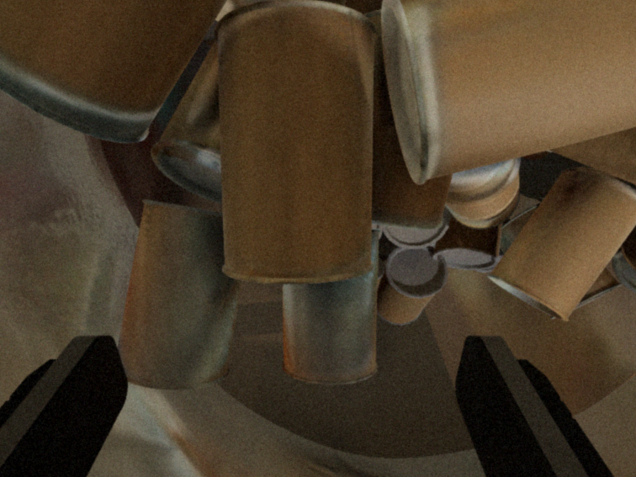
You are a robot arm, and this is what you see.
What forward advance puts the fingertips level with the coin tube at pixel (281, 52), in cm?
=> Around 6.9 centimetres forward.
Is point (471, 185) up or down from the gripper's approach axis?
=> Move down.
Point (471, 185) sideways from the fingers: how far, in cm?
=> About 12.0 centimetres to the right.
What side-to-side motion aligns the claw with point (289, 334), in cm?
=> Roughly 1.1 centimetres to the left.
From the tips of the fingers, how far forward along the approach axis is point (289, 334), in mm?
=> About 115 millimetres, forward only.
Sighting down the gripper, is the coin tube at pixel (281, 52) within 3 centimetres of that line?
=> No.
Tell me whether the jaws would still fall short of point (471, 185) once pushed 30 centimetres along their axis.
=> No.
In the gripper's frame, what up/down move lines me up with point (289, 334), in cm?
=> It's 9.9 centimetres down.
